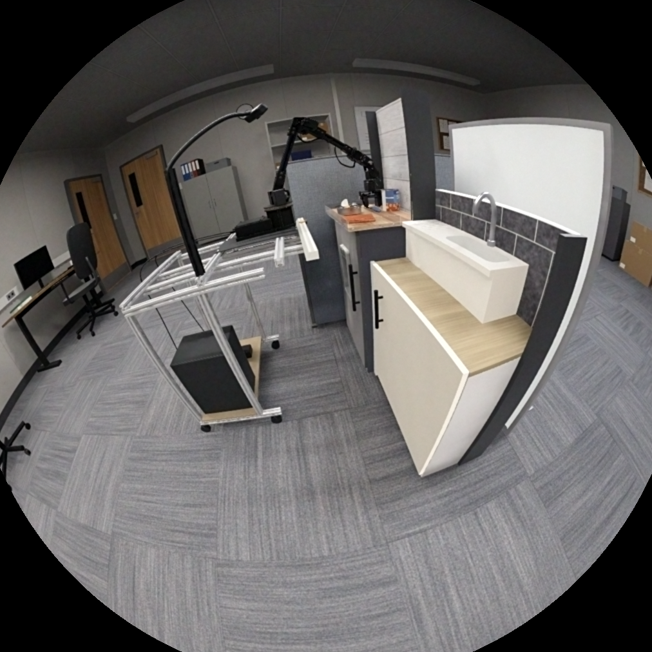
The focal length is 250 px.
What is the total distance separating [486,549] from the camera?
365 mm

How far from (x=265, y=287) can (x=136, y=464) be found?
4.875 feet

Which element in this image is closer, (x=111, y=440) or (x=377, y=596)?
(x=377, y=596)

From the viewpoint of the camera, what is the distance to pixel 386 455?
69.5 cm

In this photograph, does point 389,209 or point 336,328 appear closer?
point 389,209

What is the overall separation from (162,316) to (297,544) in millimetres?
1955

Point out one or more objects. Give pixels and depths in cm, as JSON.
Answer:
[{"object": "grey door", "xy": [346, 249], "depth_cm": 82.3}, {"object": "cupboard door", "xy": [411, 391], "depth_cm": 58.4}]

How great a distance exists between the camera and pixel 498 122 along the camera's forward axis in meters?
0.374

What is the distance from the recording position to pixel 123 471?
2.169ft

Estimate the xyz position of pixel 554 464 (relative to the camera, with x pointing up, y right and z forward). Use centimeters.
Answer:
(-47.3, 77.7, 47.7)

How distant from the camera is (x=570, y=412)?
59.5 cm

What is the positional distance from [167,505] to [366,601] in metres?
0.709

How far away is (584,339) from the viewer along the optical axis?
85.6 centimetres

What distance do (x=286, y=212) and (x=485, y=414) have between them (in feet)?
2.535

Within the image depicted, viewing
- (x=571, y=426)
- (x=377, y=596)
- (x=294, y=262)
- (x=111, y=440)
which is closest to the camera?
(x=377, y=596)

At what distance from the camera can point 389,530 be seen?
0.496 metres

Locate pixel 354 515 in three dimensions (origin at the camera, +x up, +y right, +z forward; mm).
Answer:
(-540, 79, 551)

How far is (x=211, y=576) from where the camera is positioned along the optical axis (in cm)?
38.6
